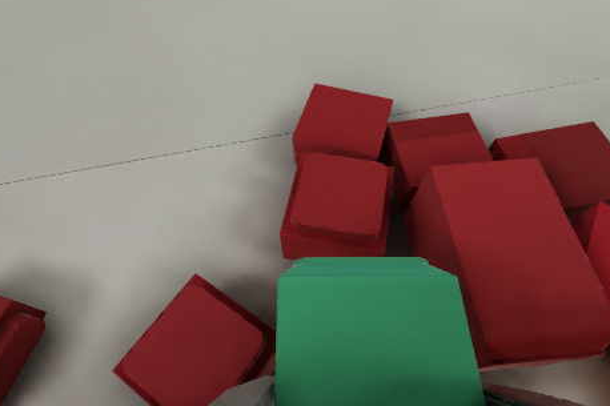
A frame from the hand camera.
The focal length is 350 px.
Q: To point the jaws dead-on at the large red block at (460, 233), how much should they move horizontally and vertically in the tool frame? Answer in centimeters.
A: right 2.9, up 2.6
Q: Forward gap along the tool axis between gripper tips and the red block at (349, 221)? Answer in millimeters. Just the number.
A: 35
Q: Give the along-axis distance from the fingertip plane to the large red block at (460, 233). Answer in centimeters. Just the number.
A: 2.4
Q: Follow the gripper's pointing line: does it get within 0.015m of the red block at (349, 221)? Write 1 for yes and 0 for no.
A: 0
